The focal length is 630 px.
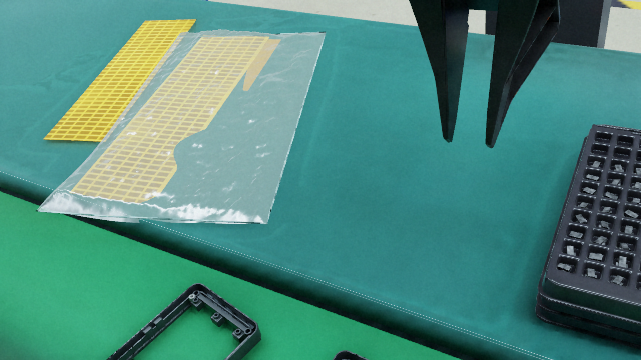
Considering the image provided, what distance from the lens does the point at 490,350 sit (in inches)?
15.37

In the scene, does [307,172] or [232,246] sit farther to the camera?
[307,172]

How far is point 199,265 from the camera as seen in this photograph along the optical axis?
0.495m

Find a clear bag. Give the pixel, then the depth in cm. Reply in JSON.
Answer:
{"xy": [213, 141], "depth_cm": 58.2}

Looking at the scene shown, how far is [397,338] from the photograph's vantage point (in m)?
0.419

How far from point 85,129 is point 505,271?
0.432 metres

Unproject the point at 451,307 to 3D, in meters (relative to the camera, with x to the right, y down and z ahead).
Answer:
(0.086, 0.084, 0.416)

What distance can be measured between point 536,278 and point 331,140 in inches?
8.72

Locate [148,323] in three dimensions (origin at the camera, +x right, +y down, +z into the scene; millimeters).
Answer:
(-121, 101, 446)

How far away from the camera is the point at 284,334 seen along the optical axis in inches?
17.13

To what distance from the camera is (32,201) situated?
0.592 m

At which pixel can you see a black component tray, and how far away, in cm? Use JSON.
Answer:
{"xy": [568, 310], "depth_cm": 38.2}

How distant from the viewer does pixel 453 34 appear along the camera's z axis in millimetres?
334

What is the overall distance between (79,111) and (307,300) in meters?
0.359

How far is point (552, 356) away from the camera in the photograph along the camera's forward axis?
37.6 centimetres

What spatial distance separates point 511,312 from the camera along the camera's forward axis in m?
0.406

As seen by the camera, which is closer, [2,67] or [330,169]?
[330,169]

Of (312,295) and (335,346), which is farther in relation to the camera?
(312,295)

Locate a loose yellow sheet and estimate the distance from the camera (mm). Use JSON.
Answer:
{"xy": [103, 91], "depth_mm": 689}

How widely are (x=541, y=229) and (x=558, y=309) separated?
81 millimetres
